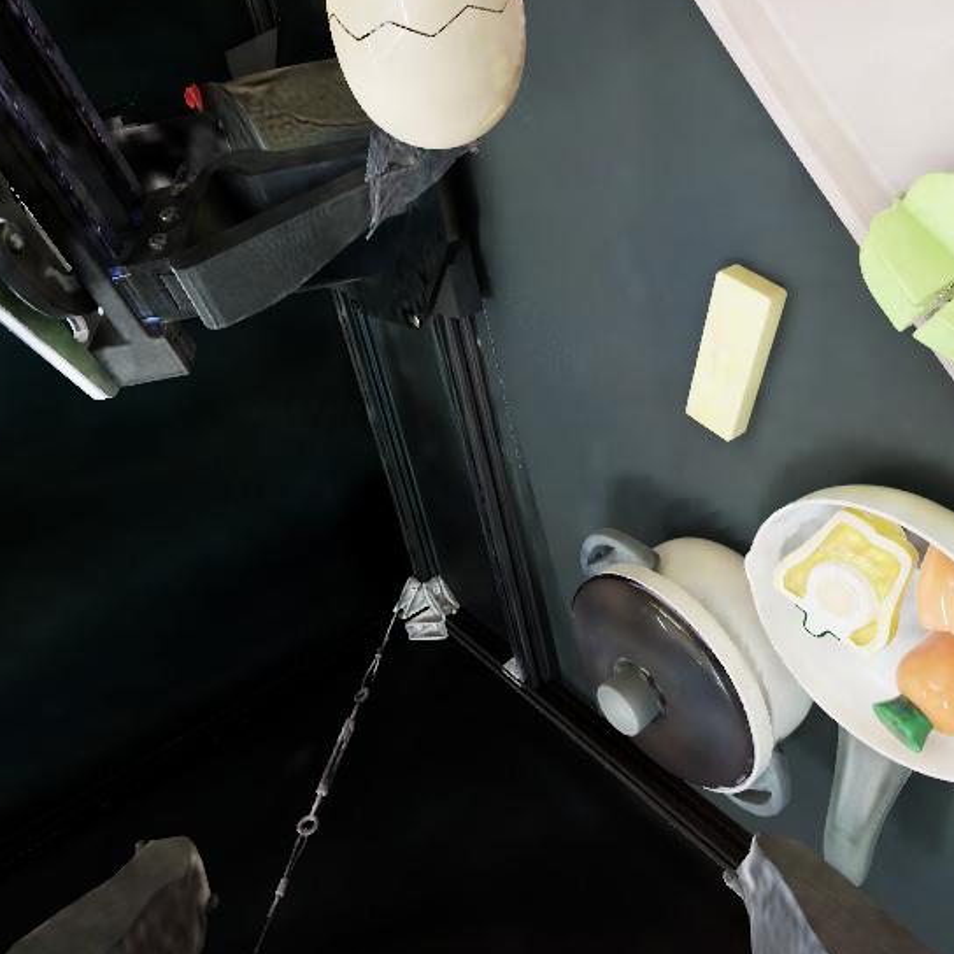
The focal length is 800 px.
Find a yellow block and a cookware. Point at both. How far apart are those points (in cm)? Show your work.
Yellow block: pixel (728, 351), depth ≈ 33.5 cm
Cookware: pixel (623, 647), depth ≈ 38.5 cm
Gap across the image ≈ 14.4 cm
Depth gap = 38.5 − 33.5 = 5.0 cm
Straight-line distance = √(gap across the image² + depth gap²) = √(14.4² + 5.0²) = 15.2 cm
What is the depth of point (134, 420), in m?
0.622
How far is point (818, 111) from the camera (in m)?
0.268
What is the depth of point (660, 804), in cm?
54.2
